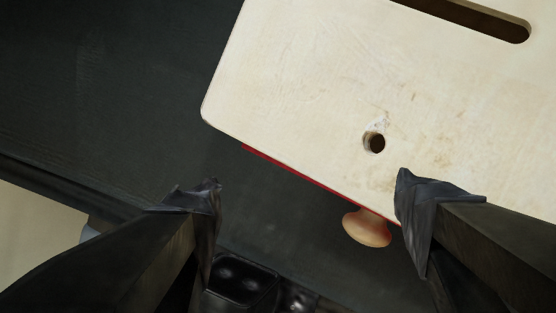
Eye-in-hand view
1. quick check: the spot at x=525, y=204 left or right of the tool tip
right
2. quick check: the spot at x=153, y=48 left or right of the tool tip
left
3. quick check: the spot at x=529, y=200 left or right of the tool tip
right
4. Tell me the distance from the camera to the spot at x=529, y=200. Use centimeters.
16.1 centimeters
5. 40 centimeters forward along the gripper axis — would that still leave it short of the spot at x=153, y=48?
nope
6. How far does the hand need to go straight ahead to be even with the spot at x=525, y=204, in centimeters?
0.9 centimeters
